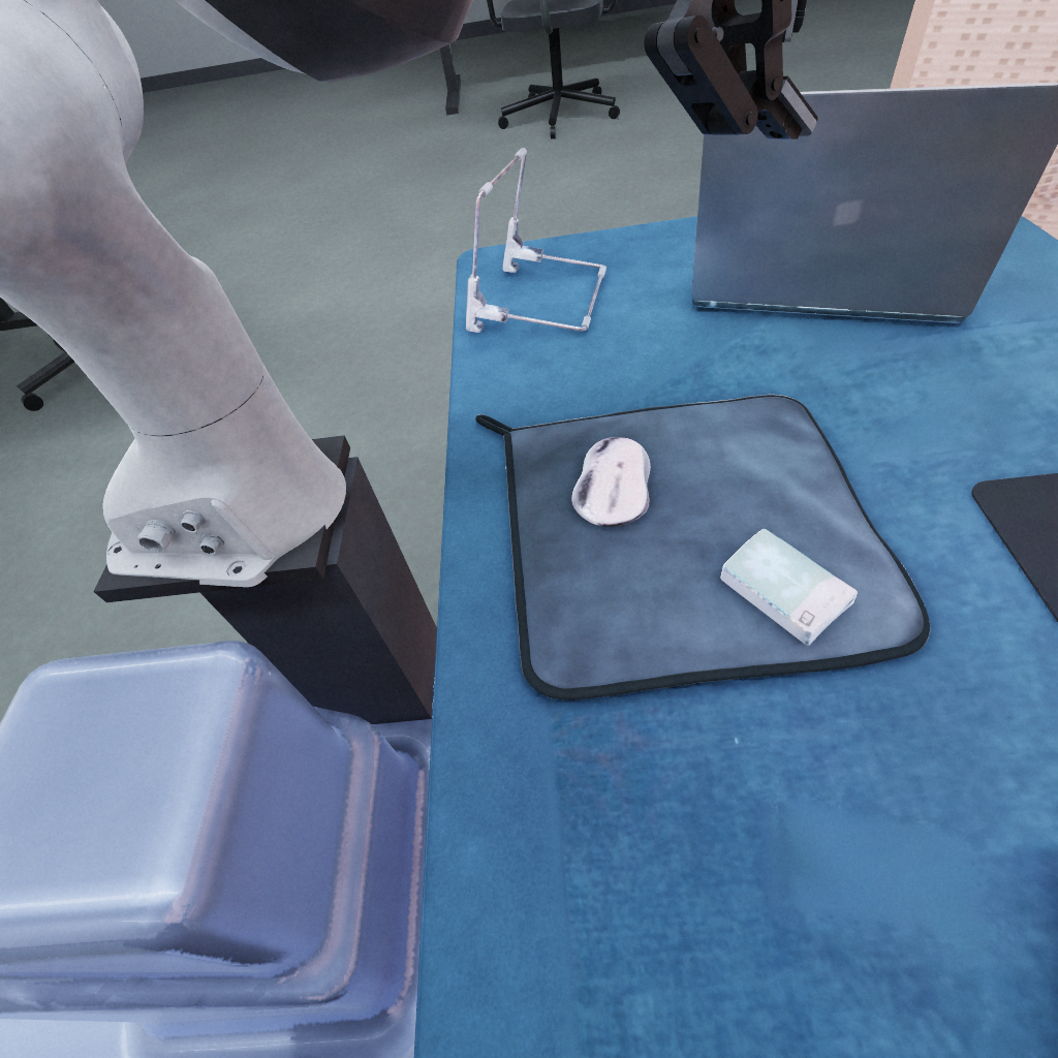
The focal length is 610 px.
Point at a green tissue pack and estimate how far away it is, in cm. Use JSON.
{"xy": [776, 581], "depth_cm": 45.3}
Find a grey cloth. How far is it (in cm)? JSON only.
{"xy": [724, 473], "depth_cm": 55.2}
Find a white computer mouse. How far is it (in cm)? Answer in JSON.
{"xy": [624, 466], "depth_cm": 53.1}
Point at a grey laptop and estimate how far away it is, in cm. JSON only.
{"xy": [927, 158], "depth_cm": 54.2}
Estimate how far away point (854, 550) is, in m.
0.482
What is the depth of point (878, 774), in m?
0.385
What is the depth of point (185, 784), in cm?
40.6
